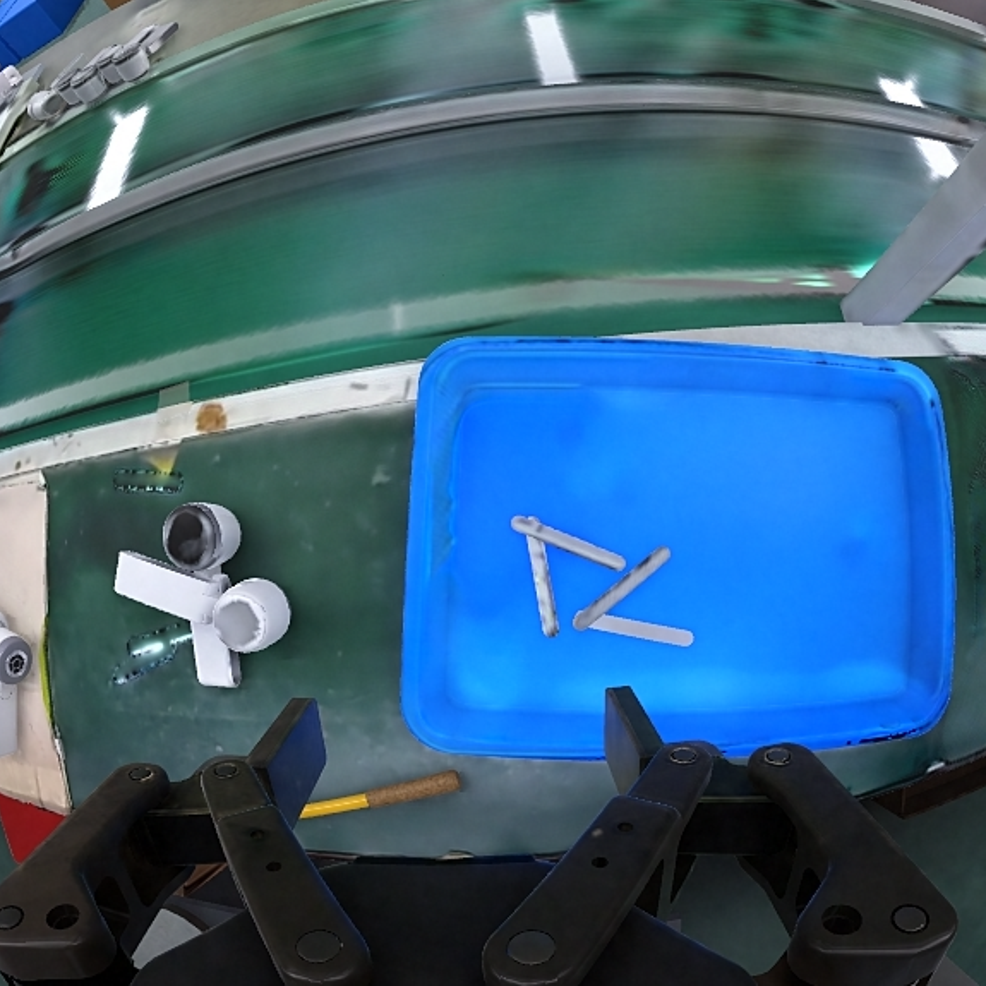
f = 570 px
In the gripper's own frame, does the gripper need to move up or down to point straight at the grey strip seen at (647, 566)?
Down.

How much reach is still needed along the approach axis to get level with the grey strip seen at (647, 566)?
29.4 cm.

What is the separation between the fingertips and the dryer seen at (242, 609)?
32.7 cm.

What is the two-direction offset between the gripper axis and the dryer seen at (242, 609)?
Left 18.9 cm; down 5.5 cm.

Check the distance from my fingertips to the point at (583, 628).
30.6 cm.

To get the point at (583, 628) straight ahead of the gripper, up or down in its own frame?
Down.

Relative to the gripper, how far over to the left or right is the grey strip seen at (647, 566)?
Right 13.7 cm.

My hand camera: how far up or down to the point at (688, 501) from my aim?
Up 2.7 cm.

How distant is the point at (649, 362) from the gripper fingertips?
37.1 cm.

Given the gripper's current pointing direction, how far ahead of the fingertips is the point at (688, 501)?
30.7 cm.

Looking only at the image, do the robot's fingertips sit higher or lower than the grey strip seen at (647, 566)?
Lower.

